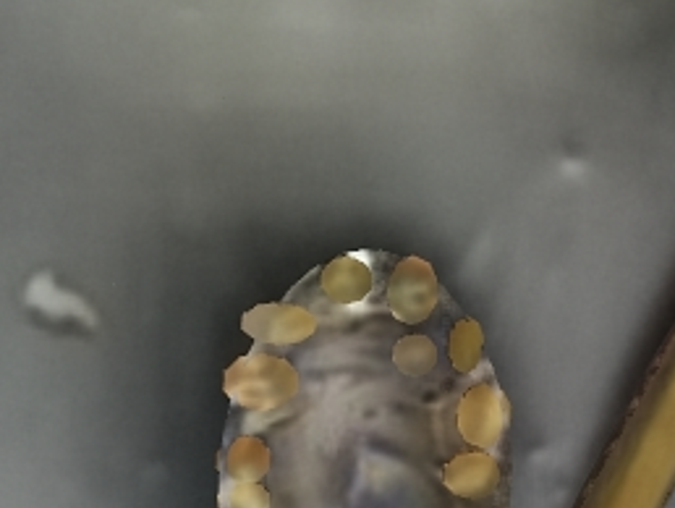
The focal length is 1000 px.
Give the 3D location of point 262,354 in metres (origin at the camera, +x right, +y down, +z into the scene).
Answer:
(-0.011, 0.016, 0.160)

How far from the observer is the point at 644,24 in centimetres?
17.0

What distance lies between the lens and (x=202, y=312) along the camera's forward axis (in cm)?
16.7

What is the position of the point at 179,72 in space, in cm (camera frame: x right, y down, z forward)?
(-2.5, -3.0, 16.4)

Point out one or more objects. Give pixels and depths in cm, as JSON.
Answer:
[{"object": "steel spoon", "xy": [414, 456], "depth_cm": 16.9}]

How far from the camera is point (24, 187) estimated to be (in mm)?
164

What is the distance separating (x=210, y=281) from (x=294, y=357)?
0.019 metres

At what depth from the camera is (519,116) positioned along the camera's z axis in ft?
0.556

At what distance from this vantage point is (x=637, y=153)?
17.2 cm

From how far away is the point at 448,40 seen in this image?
168 millimetres

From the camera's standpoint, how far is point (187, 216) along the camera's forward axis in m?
0.166

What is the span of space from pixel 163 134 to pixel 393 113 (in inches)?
1.50

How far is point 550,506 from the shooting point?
0.573ft
